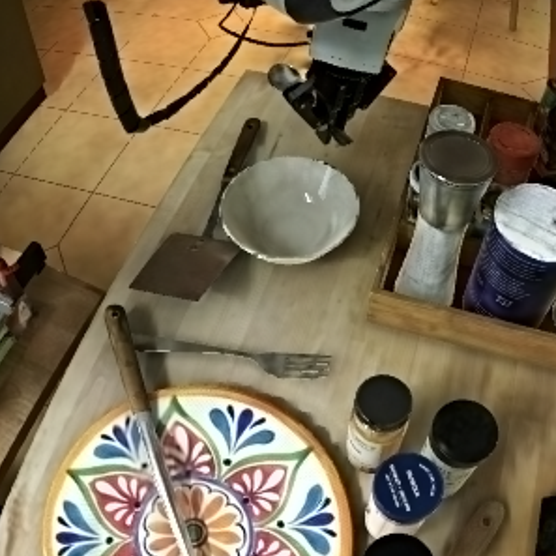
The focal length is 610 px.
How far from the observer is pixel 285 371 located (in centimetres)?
57.4

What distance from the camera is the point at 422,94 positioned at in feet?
7.410

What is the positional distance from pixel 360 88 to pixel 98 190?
1.575m

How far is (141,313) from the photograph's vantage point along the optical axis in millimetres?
621

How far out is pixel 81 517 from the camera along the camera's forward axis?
0.486 m

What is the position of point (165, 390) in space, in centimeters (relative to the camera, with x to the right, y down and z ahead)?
(-10.4, 10.1, 55.0)

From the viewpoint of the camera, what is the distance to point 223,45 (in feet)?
8.175

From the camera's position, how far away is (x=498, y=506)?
1.561ft

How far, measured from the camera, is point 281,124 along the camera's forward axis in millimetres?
780

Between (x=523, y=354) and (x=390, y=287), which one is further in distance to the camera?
(x=390, y=287)

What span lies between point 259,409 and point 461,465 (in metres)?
0.195

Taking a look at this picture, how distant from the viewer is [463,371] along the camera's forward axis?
0.565 meters

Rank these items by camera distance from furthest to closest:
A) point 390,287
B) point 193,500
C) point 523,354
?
point 390,287 > point 523,354 > point 193,500

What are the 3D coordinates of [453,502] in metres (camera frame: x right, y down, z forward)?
(0.149, 0.196, 0.491)

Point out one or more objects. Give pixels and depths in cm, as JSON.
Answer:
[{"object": "dark bottle", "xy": [551, 160], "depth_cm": 66.9}, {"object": "white bowl", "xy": [292, 208], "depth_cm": 68.1}]

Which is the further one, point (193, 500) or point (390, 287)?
point (390, 287)

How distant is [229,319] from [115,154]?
65.83 inches

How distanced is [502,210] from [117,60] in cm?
34.3
